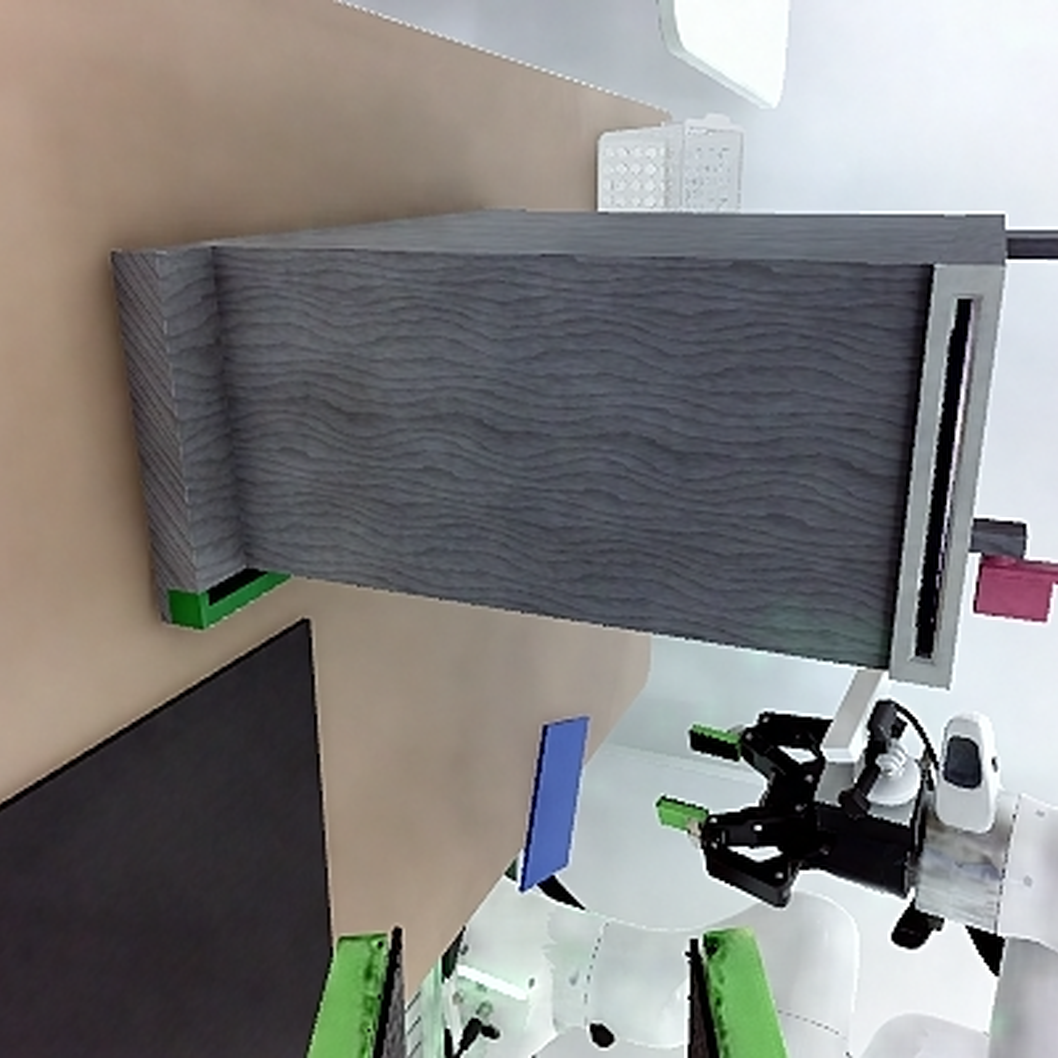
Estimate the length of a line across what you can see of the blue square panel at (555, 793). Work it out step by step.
Actual span ≈ 14.0 cm
Endpoints: (543, 880), (566, 719)
Span in the image = √((566 − 543)² + (880 − 719)²) = 163 px
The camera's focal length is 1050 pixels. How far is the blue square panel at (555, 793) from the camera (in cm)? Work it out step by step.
Distance = focal length × actual span ÷ span in the image = 1050 × 14.0 ÷ 163 = 90.2 cm
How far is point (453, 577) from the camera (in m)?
0.406
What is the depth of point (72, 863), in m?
0.398
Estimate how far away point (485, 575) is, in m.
0.400
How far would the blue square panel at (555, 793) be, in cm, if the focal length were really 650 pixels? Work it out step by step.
Distance = focal length × actual span ÷ span in the image = 650 × 14.0 ÷ 163 = 55.8 cm
